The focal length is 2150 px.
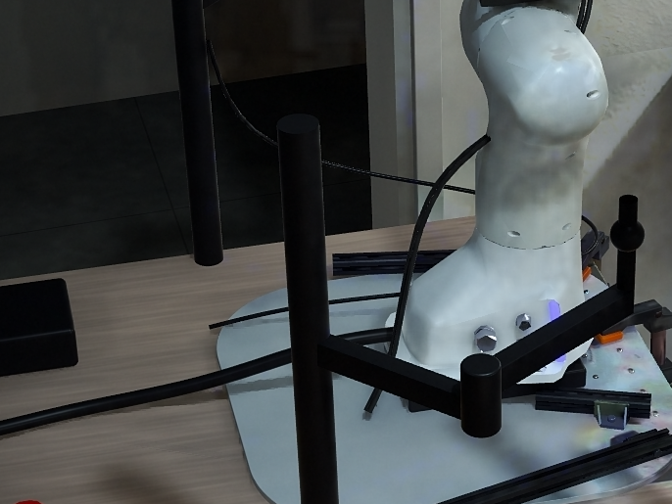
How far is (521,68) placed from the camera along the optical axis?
6.720 ft

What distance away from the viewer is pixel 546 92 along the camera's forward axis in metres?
2.032

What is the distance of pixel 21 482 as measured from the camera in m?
2.199

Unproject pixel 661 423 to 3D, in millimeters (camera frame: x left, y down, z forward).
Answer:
(-340, 179, 2239)

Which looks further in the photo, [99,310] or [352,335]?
[99,310]

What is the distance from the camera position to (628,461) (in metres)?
2.177

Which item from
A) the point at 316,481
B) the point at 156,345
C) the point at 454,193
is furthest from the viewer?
the point at 454,193

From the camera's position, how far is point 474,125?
2.919 meters

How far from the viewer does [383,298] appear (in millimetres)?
2454

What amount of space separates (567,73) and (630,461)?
416 millimetres

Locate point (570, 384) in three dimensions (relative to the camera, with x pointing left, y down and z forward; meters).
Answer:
(-0.250, 0.141, 2.288)

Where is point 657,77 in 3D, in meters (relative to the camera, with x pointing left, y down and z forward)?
(-0.442, -0.239, 2.949)

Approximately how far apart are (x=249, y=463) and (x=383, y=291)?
347 millimetres

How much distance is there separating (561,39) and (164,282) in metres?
0.661

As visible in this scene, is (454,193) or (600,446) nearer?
(600,446)

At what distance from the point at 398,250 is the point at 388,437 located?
0.380 meters

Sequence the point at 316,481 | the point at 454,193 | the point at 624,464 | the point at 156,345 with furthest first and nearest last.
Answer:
the point at 454,193 → the point at 156,345 → the point at 624,464 → the point at 316,481

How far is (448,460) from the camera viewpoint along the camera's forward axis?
2.197 metres

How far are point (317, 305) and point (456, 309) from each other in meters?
0.418

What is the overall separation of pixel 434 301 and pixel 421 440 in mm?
146

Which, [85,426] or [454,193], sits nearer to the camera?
[85,426]

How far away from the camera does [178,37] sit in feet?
7.825

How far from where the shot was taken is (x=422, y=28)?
2.807 meters
